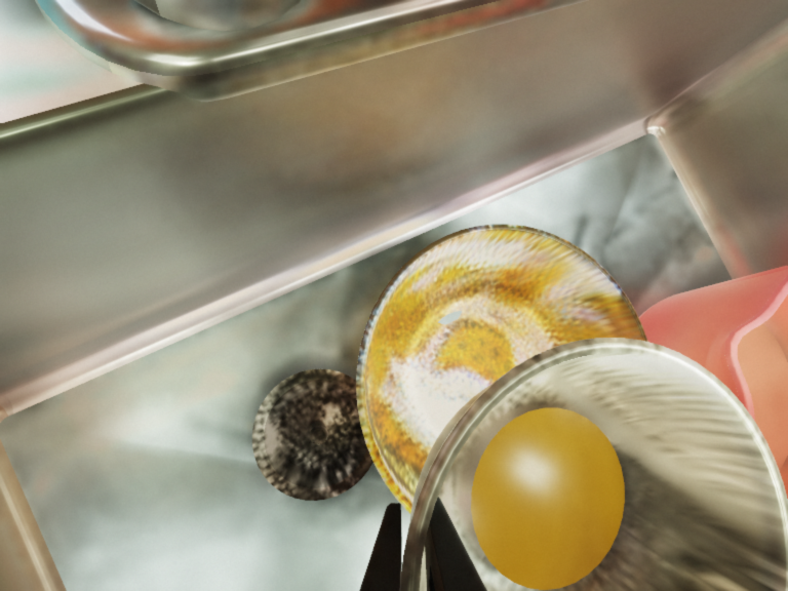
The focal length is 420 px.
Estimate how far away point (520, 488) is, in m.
0.143
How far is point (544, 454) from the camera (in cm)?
14.6
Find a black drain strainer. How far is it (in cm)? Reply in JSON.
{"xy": [320, 403], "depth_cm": 25.2}
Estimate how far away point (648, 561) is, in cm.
14.5
